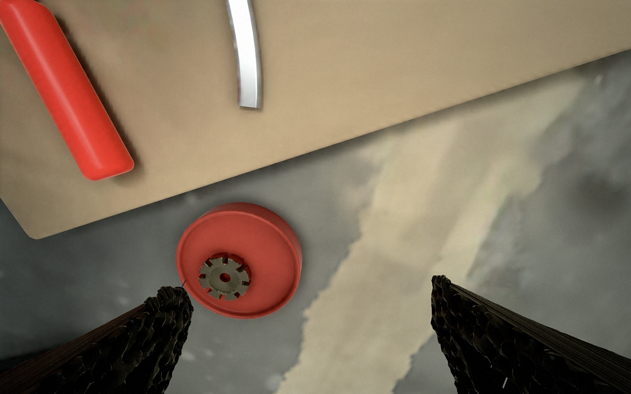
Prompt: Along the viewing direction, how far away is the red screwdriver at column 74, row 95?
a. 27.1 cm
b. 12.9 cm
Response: b.

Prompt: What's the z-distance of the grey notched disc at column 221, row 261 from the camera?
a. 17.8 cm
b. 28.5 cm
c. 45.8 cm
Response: a.

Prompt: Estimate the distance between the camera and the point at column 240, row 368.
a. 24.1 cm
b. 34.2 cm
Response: a.

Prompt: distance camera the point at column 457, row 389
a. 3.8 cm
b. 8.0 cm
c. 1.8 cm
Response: b.

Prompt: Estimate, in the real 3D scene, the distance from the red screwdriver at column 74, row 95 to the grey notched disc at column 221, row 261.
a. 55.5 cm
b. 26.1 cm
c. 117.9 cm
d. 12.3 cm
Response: d.

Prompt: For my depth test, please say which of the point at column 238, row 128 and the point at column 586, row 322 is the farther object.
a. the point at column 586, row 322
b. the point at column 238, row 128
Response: a.

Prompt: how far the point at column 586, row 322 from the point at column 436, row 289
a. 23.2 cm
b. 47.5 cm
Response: a.

